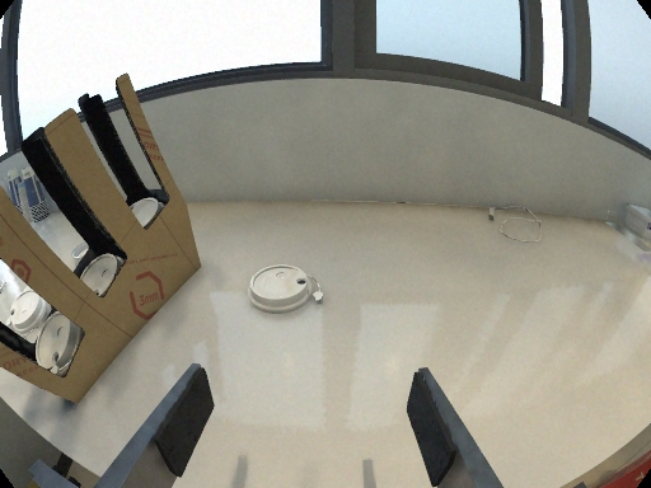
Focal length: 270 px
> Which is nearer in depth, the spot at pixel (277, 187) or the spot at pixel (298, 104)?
The spot at pixel (298, 104), by the look of it.
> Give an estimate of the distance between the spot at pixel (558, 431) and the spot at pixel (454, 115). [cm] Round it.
About 64 cm apart.
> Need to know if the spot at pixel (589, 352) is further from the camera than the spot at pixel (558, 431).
yes
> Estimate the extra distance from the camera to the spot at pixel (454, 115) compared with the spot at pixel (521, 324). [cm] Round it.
The spot at pixel (454, 115) is farther by 26 cm.
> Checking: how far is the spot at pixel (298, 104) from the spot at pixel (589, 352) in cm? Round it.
Straight line: 71 cm.
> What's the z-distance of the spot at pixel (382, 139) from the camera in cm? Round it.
The camera is 60 cm from the spot at pixel (382, 139).
